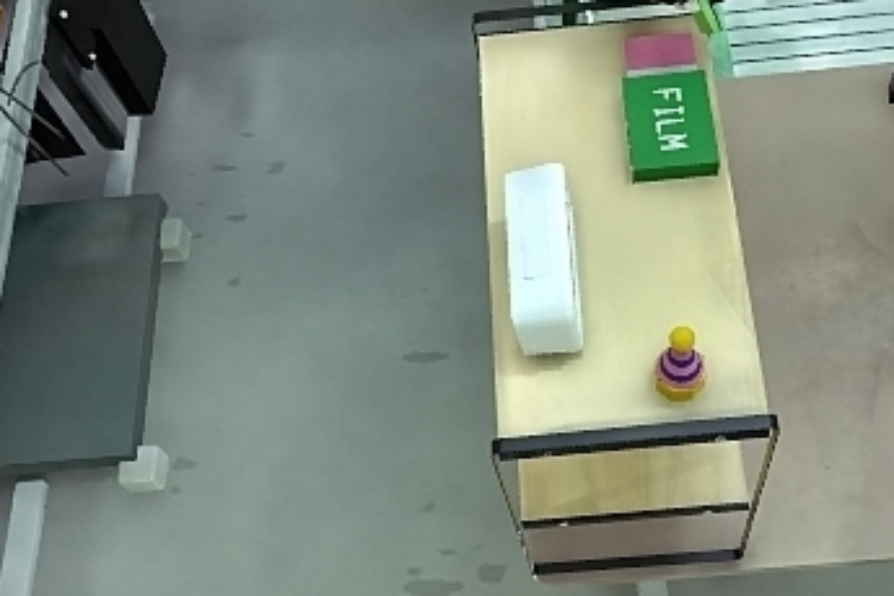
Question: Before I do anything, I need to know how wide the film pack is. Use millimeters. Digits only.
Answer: 69

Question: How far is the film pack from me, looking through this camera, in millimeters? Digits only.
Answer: 914

